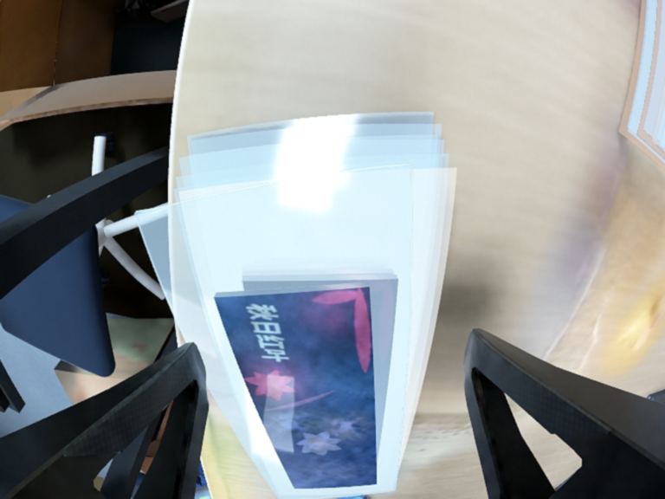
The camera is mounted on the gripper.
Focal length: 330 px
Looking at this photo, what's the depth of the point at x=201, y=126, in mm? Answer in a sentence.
In camera coordinates, the point at x=201, y=126 has a depth of 97 millimeters.
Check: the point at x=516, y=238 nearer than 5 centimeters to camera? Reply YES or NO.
NO
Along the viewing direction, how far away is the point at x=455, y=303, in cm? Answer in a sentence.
From the viewpoint of this photo, the point at x=455, y=303 is 13.0 centimeters away.
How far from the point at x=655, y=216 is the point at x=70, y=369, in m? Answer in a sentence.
The estimated distance from the point at x=655, y=216 to the point at x=70, y=369 is 1.271 meters.
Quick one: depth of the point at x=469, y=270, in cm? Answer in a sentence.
The point at x=469, y=270 sits 12.4 centimeters from the camera.
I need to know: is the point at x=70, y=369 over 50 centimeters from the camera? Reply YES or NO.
YES
